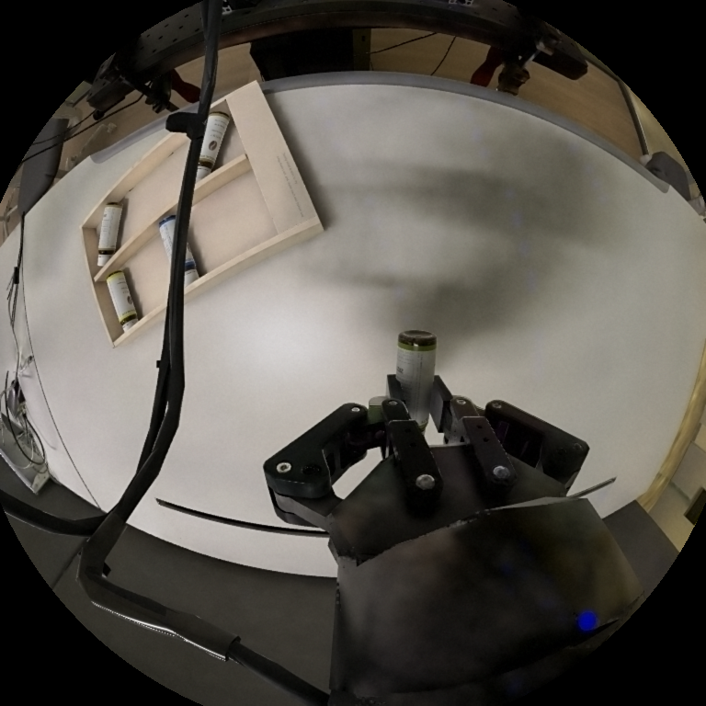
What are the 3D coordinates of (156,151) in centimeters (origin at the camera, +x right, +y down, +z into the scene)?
(-21.0, -21.6, 16.7)

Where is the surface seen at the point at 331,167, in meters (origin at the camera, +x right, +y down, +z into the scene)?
(-0.020, -0.169, 0.199)

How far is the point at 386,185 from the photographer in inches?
8.00

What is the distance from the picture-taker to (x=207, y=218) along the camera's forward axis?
0.211 m

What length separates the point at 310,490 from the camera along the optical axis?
77mm

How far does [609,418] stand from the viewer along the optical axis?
10.66 inches

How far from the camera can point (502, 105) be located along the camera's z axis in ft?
0.535

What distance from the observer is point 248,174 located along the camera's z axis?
7.84 inches

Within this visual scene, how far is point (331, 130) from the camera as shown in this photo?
18.7cm

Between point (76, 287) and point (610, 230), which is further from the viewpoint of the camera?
point (76, 287)

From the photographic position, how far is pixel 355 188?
20.5 cm

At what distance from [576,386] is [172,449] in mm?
558

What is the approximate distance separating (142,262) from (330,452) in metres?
0.300

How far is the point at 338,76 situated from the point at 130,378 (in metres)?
0.444

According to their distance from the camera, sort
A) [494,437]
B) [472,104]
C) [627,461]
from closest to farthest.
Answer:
1. [494,437]
2. [472,104]
3. [627,461]

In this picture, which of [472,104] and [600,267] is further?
[600,267]

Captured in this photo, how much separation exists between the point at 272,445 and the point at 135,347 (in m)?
0.216

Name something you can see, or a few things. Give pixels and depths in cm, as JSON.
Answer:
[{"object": "white bottle", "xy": [114, 216], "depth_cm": 18.8}]
